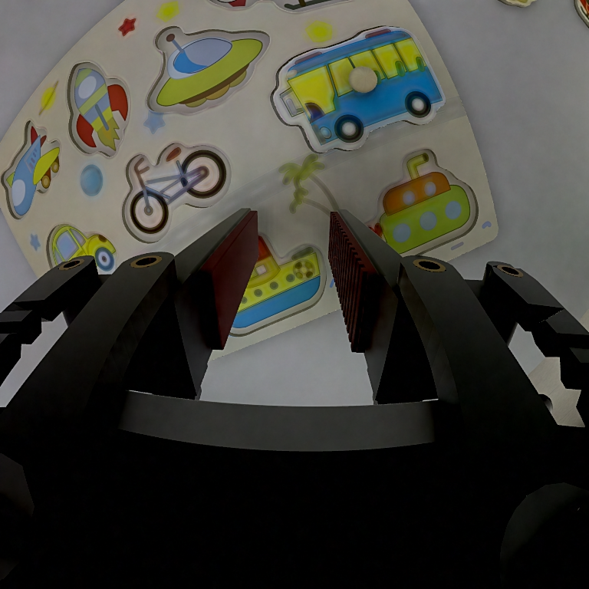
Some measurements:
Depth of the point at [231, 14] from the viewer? 9.2 centimetres.
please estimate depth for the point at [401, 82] 10.6 centimetres.
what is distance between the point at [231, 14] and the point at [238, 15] 0.4 centimetres.
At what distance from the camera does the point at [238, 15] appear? 9.3 centimetres.
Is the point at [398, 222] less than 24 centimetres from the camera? Yes.
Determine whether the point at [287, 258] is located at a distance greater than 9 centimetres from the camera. Yes.
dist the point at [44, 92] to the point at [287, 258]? 19.7 centimetres.
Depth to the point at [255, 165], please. 13.0 centimetres.
